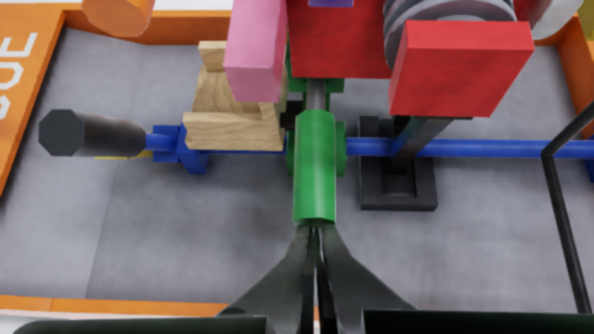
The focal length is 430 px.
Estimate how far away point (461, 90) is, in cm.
10.1
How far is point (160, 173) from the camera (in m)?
0.249
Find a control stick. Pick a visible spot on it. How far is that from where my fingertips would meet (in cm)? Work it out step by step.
Where the fingertips would meet: pixel (314, 220), depth ≈ 14.2 cm
Control stick: pixel (106, 133), depth ≈ 14.7 cm
Forward = object depth - fingertip depth = 14.7 - 14.2 = 0.5 cm
Right of the fingertips ≈ -7.2 cm
Down from the fingertips ≈ -2.9 cm
Distance = √(forward² + right² + down²) = √(0.5² + (-7.2)² + (-2.9)²) = 7.8 cm
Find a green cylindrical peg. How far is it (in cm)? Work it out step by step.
Pixel: (306, 209)
Opposite edges: (294, 152), (335, 152)
Apparent size = 335 - 294 = 41 px
Physical size ≈ 1.4 cm
Distance from the camera = focal length · physical size / apparent size = 430 · 1.4 / 41 = 14.7 cm
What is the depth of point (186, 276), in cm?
22.3
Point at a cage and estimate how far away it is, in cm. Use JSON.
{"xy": [575, 124], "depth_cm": 12.3}
